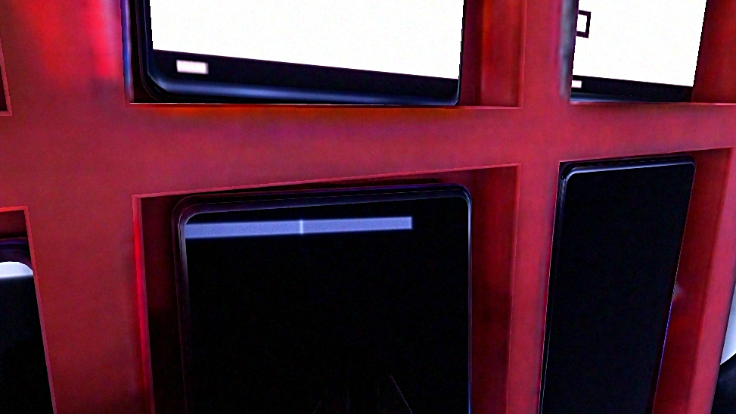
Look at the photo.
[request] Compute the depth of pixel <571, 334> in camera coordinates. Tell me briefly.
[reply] Depth: 14.8 centimeters.
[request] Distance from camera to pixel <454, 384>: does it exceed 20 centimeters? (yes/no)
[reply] no
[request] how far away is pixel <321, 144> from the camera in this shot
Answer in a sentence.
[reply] It's roughly 9.0 centimeters from the lens.
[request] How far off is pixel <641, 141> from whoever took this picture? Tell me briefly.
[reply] Roughly 13.7 centimeters.
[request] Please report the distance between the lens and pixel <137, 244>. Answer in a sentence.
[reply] I'd say 7.7 centimeters.
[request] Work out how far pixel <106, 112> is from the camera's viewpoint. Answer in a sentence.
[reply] Its depth is about 7.2 centimeters.
